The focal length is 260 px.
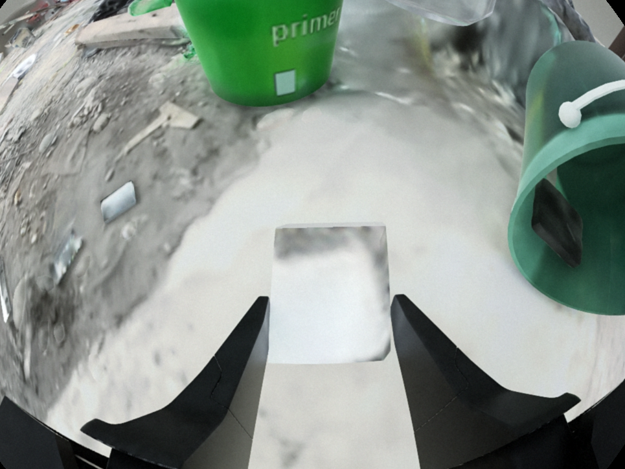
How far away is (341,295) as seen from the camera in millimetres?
97

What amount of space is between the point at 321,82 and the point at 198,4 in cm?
17.1

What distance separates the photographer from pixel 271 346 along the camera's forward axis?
0.311ft

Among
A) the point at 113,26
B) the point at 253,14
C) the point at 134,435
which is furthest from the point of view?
the point at 113,26

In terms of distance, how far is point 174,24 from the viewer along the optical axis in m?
0.301

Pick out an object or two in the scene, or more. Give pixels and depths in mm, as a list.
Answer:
- small silvery slab (108, 208): 226 mm
- black block (554, 209): 163 mm
- white rectangular slab (317, 288): 97 mm

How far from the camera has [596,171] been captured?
0.180 meters

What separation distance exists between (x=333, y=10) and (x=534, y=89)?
20.5 centimetres

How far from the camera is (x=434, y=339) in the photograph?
0.075 m

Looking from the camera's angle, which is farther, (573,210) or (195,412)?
(573,210)

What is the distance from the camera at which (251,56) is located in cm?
20.3

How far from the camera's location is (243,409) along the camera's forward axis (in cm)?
6.4

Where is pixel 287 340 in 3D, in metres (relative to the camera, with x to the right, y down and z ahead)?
(-0.009, 0.040, 0.094)

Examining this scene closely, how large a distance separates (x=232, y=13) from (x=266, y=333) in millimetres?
233

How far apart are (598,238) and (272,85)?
382mm

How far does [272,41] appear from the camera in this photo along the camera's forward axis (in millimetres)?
190

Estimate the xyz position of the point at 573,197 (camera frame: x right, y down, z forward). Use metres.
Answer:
(0.298, -0.042, 0.192)

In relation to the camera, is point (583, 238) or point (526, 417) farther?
point (583, 238)
